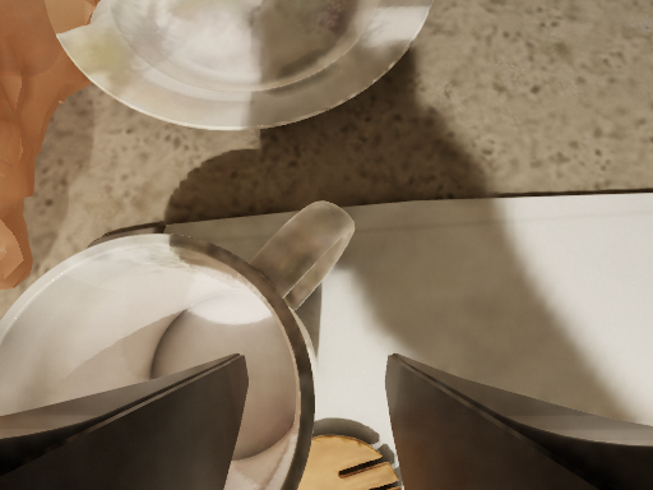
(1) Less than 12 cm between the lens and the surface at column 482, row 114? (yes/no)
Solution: no
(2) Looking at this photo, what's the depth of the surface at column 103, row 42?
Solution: It's about 22.0 cm away.
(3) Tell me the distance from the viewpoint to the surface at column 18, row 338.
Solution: It's about 10.9 cm away.
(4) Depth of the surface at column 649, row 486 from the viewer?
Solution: Looks like 2.4 cm.
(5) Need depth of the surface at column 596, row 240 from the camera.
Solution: Looks like 21.1 cm.
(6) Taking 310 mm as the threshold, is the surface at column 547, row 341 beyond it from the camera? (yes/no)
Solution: no
